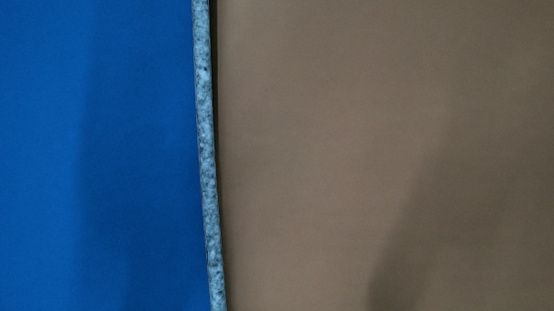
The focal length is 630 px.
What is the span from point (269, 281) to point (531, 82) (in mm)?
87

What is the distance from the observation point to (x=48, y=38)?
15.2cm

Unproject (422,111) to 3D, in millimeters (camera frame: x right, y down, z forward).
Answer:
(38, -12, 166)

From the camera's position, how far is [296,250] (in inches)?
6.67

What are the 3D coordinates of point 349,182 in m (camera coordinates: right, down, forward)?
(0.019, 0.007, 0.168)

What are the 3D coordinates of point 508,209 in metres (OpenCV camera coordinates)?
(0.062, 0.015, 0.169)

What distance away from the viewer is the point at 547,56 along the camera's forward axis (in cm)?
16.5

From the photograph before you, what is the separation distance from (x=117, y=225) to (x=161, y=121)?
0.094ft

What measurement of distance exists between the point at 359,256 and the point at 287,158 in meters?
0.033

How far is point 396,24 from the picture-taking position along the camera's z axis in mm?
164

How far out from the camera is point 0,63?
153 millimetres

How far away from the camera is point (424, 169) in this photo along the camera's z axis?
16.8cm

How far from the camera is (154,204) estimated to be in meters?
0.161

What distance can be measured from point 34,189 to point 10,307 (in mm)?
32

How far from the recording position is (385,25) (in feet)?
0.538

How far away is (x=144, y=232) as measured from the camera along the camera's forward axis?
0.161 metres

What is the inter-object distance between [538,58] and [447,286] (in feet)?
0.212

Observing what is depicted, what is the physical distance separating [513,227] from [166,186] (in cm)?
9.2
